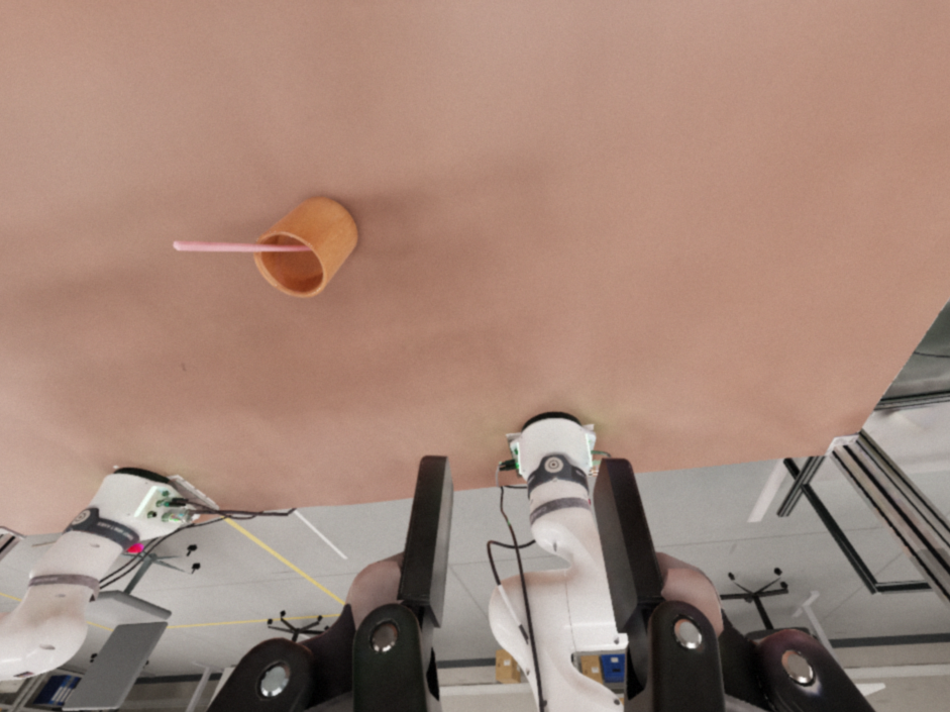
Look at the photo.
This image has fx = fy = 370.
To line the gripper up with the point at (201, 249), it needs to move 31 centimeters to the left.
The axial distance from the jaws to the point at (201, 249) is 30 centimeters.
